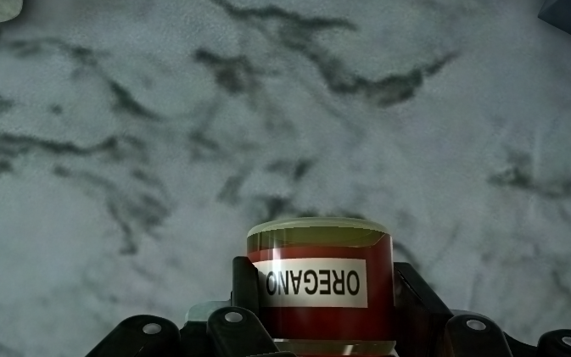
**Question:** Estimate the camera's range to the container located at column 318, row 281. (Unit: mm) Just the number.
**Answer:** 144

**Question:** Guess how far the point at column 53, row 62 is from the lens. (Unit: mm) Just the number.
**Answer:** 230

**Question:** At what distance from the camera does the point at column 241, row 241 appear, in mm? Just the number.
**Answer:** 226

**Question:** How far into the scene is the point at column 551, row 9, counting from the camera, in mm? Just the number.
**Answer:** 252

